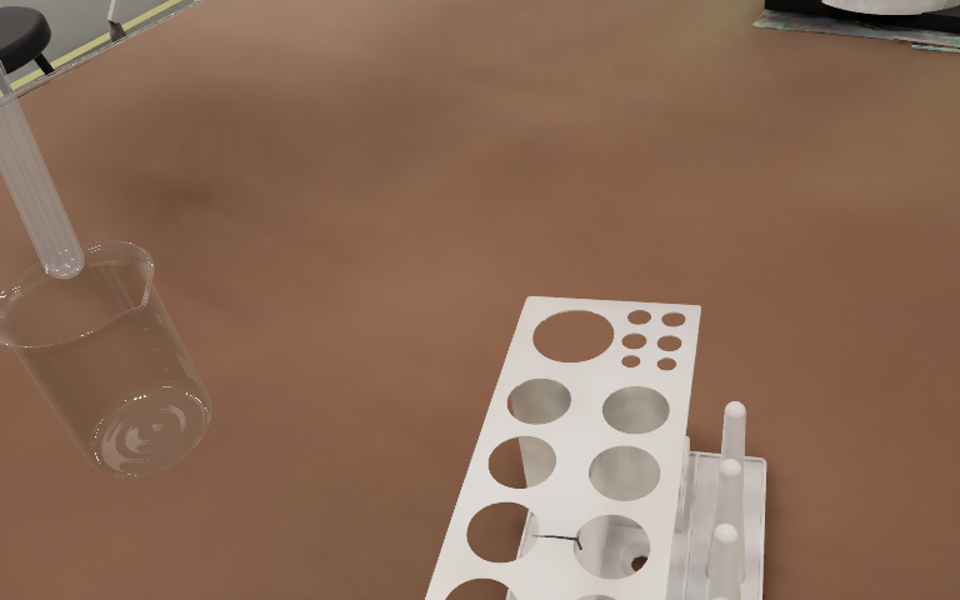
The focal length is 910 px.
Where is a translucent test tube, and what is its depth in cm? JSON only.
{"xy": [20, 163], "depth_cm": 39.5}
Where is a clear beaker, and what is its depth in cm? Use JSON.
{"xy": [108, 378], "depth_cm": 42.0}
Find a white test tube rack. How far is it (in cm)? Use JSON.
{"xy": [606, 478], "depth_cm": 37.5}
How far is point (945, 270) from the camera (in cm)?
49.2
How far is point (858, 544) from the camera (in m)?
0.38
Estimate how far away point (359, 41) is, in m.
0.84
